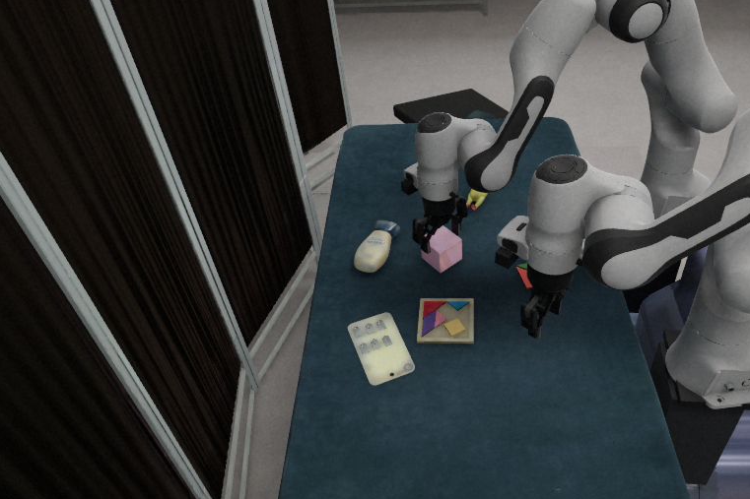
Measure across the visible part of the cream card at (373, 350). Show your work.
True size ≈ 9.8 cm
Endpoints: (358, 357), (402, 339)
Apparent size = √((402 - 358)² + (357 - 339)²) = 48 px
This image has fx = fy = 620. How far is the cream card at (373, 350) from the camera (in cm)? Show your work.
Depth = focal length · true size / apparent size = 620 · 9.8 / 48 = 126.6 cm
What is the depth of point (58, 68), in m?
1.060
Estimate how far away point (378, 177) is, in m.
1.764
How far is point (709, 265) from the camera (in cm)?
108.9
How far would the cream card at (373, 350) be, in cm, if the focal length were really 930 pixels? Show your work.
Depth = focal length · true size / apparent size = 930 · 9.8 / 48 = 189.9 cm
